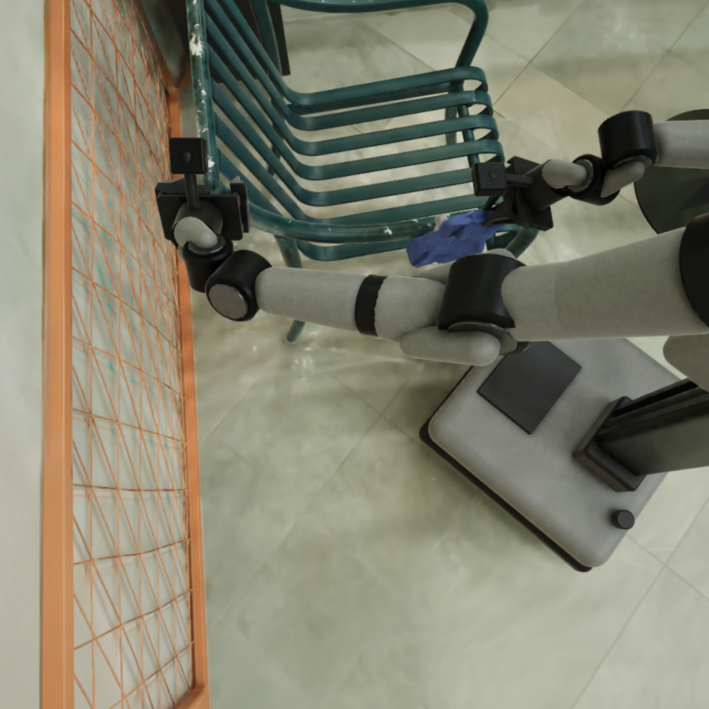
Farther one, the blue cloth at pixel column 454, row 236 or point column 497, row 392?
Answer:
point column 497, row 392
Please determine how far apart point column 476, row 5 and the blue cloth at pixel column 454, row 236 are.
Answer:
roughly 22.7 inches
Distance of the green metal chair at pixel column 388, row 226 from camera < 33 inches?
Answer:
no
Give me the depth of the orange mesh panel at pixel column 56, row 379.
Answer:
roughly 34.5 inches
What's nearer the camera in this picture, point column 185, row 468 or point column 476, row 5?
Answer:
point column 476, row 5
